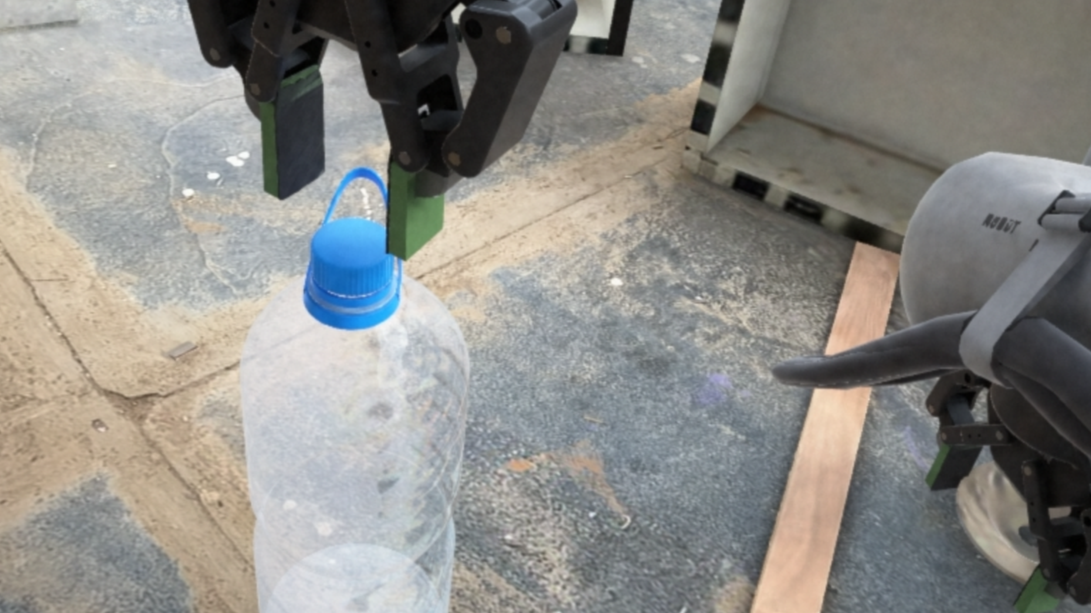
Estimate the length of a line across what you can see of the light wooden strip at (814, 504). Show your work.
Actual span ≈ 3.9 cm
Opposite edges: (781, 496), (842, 512)
Span in the image = √((842 - 781)² + (512 - 496)²) = 63 px
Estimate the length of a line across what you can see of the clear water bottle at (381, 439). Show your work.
Actual span ≈ 8.5 cm
Opposite edges: (245, 439), (463, 439)
Span in the image = 463 - 245 = 218 px
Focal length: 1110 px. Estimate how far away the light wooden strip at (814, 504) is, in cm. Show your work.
Distance = focal length · actual span / span in the image = 1110 · 3.9 / 63 = 68.7 cm
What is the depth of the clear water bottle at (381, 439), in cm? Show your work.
Distance = focal length · actual span / span in the image = 1110 · 8.5 / 218 = 43.3 cm
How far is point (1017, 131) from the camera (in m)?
0.975
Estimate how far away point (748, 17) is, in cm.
93.9
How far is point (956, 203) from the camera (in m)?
0.457
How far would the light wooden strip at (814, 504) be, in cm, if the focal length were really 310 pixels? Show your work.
Distance = focal length · actual span / span in the image = 310 · 3.9 / 63 = 19.2 cm
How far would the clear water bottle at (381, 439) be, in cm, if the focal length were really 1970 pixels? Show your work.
Distance = focal length · actual span / span in the image = 1970 · 8.5 / 218 = 76.8 cm
